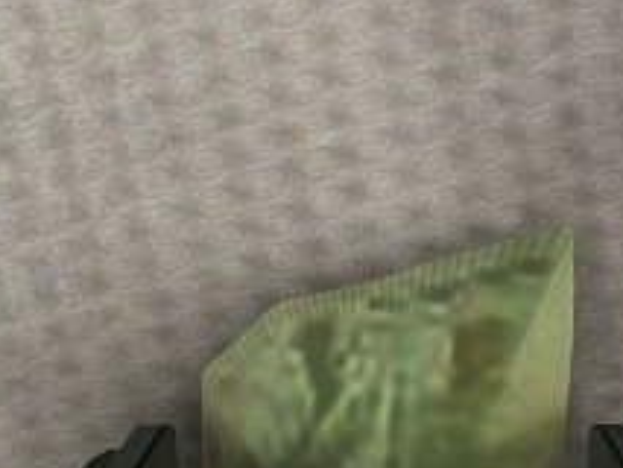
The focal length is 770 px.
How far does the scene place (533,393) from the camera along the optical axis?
145 millimetres

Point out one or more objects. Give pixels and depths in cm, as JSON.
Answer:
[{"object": "yellow green packet", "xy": [334, 431], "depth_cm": 14.3}]

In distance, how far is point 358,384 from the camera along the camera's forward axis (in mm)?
146

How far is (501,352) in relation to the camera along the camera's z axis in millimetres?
142

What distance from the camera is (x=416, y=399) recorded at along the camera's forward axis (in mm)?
142

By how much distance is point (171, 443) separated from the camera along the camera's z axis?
0.521 feet
